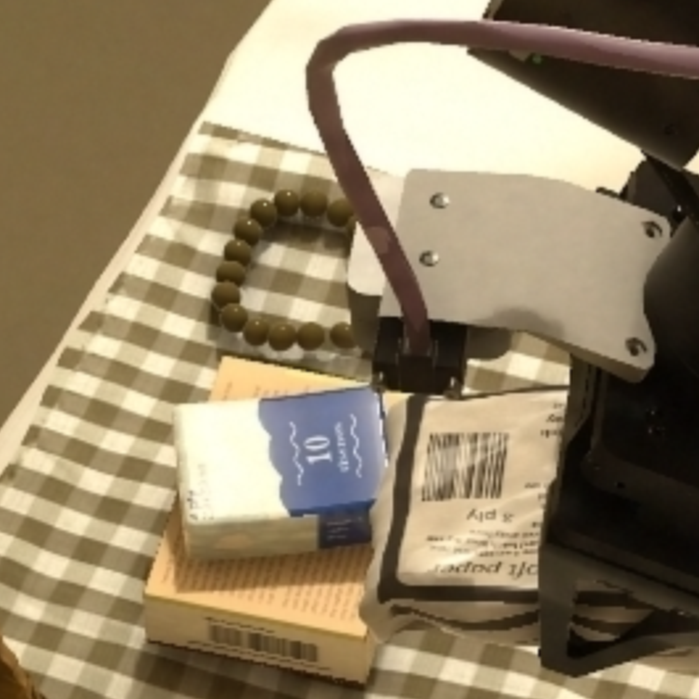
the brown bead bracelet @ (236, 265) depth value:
57.2 inches.
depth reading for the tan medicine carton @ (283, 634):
52.7 inches.
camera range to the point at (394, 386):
39.8 inches.
